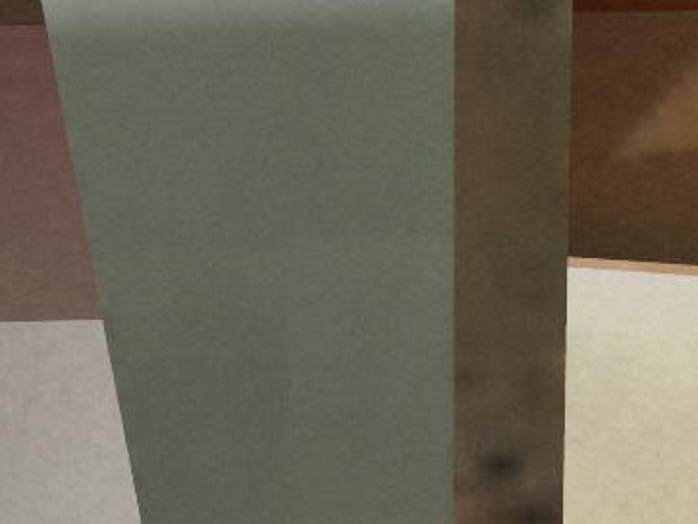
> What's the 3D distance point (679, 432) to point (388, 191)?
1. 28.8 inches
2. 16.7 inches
1. 28.8 inches
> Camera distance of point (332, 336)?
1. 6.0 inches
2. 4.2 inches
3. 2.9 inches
3. 2.9 inches
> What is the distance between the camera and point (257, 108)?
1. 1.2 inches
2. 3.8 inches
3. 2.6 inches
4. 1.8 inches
3. 2.6 inches
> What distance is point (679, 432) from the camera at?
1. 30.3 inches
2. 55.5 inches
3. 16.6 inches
1. 30.3 inches
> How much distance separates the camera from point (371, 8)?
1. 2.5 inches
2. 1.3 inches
1. 2.5 inches
